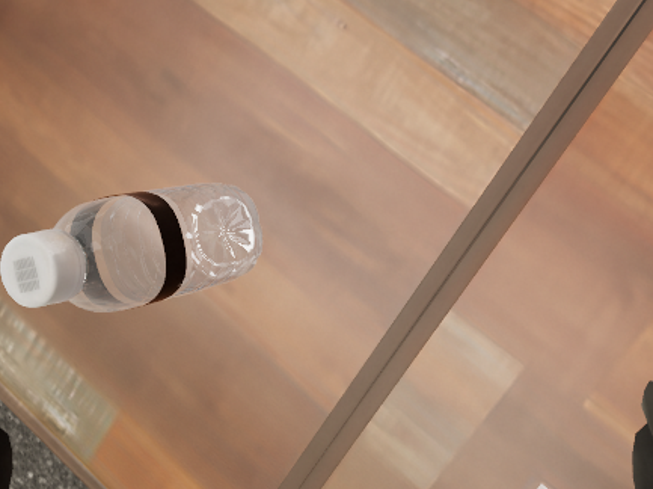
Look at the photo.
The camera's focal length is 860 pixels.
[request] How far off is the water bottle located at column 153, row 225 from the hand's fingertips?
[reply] The fingertips are 32.2 cm from the water bottle located at column 153, row 225.
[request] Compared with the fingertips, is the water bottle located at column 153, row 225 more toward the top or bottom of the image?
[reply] The water bottle located at column 153, row 225 is closer to the top edge than the fingertips.
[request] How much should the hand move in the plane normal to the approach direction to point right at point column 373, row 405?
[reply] The alignment correction needed for point column 373, row 405 in the gripper's own frame is 0.5 cm right and 26.1 cm down.
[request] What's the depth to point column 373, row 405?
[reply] Roughly 48.7 cm from the viewpoint.
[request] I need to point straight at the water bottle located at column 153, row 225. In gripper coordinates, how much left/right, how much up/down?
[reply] The alignment correction needed for the water bottle located at column 153, row 225 in the gripper's own frame is 10.1 cm left and 13.4 cm down.
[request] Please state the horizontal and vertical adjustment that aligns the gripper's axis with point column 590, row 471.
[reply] Shift 11.8 cm right and 26.0 cm down.
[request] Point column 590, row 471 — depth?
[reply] That's 44.2 cm.
